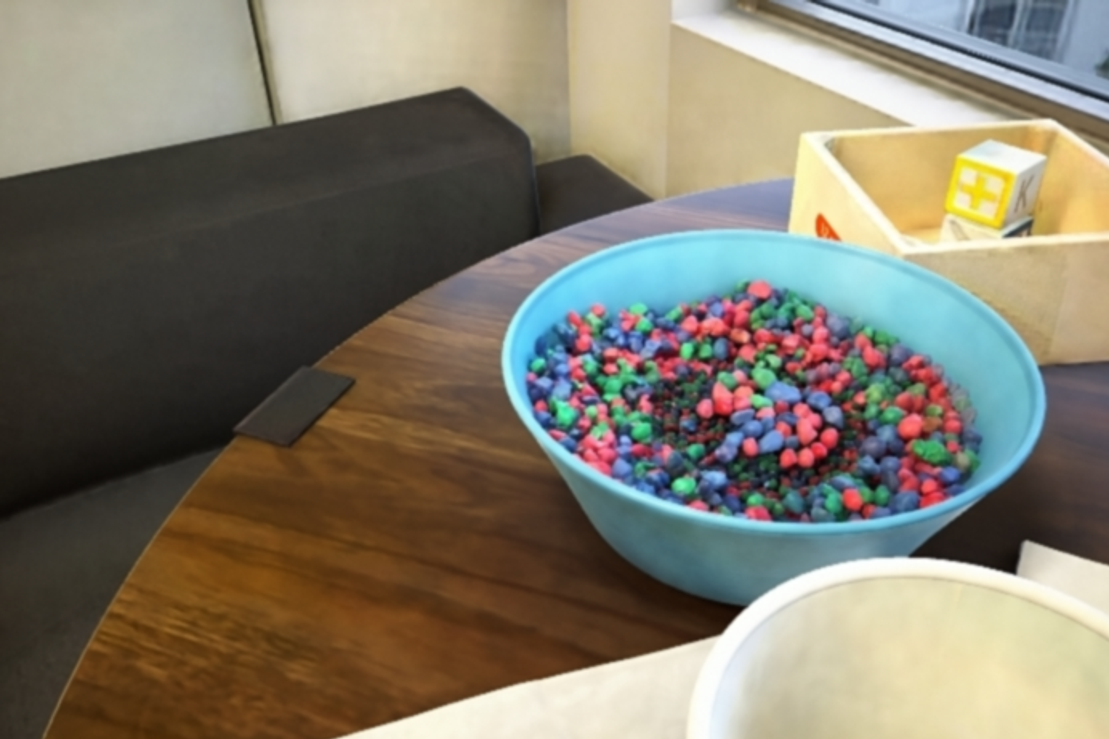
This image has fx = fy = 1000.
The toy block located at [1010, 175] or the blue bowl located at [648, 536], which one's closer? blue bowl
how wide the toy block located at [1010, 175] is? In centimetres, please. Leave out the unit. 4.2
distance from the blue bowl located at [648, 536] to the toy block located at [1010, 175]? In centimetres, please. Leave out the unit. 27.1
